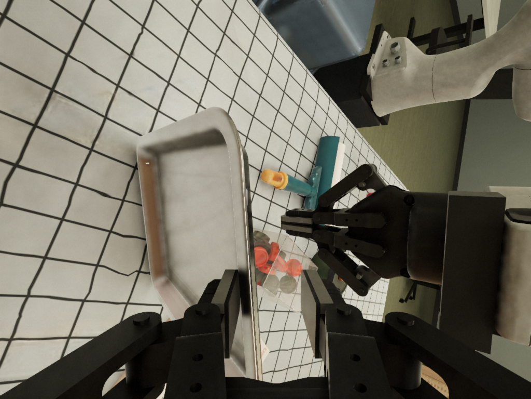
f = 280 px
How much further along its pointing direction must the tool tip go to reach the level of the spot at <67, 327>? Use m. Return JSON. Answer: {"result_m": 0.137}
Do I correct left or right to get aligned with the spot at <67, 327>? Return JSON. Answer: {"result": "left"}
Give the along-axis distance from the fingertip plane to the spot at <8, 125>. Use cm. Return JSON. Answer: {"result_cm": 11.7}
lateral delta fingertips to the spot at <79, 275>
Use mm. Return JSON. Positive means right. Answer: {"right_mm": -195}
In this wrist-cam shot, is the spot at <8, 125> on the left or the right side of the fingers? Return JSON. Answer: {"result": "left"}
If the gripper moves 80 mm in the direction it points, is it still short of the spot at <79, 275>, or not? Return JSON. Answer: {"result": true}
